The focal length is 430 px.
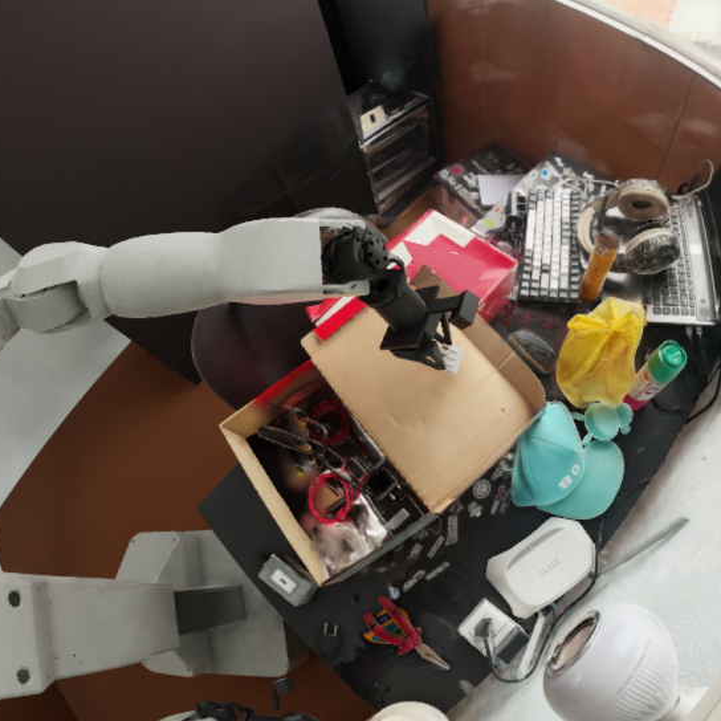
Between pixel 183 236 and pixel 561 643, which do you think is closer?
pixel 561 643

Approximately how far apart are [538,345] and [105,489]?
1948 millimetres

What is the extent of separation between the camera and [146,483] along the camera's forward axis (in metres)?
1.723

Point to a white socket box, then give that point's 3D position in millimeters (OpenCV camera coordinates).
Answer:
(484,623), at (189, 413, 575)

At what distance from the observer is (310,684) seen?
1.252 metres

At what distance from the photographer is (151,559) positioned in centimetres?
114.8

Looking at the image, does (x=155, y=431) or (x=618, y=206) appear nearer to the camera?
(x=618, y=206)

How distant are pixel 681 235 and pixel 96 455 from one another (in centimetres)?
240.7

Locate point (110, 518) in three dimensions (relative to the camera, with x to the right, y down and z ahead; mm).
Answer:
(-1163, 726, 1692)

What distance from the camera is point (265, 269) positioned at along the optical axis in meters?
0.476

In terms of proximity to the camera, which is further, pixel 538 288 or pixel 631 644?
pixel 538 288

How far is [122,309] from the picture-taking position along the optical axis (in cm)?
48.3

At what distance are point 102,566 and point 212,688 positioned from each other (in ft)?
2.474

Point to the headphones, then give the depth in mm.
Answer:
[631,196], 736 mm

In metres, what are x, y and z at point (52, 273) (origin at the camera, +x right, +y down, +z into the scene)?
(-0.392, -0.109, 0.448)

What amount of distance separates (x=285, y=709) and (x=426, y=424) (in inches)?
53.92

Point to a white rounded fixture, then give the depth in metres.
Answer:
[594,692], 0.185 metres

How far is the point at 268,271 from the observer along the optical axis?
47.6cm

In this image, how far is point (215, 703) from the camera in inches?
21.52

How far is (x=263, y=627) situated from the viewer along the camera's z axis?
1151mm

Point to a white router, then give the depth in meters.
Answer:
(521, 586), 0.614 meters

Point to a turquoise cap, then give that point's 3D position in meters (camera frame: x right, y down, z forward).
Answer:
(587, 487), at (0.381, 0.215, 0.641)
